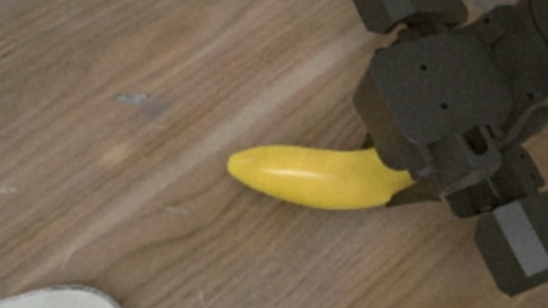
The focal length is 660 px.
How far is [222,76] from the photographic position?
42.9 centimetres

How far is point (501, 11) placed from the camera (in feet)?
0.95

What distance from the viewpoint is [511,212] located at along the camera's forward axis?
0.996ft

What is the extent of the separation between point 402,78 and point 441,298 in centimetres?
17.7

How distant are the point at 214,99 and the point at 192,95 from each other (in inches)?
0.53

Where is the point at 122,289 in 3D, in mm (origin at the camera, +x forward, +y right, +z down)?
(363, -82, 74)

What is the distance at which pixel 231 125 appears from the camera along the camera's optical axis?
416 mm

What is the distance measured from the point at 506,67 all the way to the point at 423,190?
96mm

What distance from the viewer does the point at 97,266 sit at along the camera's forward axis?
365 mm

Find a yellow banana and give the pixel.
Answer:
(353, 175)

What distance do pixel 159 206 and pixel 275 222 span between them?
6.9 cm

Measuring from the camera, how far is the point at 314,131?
428mm

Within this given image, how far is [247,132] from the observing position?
0.42m

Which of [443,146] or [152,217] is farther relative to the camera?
[152,217]

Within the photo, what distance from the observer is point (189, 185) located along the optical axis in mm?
394

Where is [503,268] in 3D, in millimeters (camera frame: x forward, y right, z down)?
(306, 108, 54)

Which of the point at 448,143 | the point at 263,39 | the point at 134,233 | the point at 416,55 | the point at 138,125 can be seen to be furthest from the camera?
the point at 263,39

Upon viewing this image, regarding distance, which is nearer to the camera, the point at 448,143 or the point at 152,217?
the point at 448,143
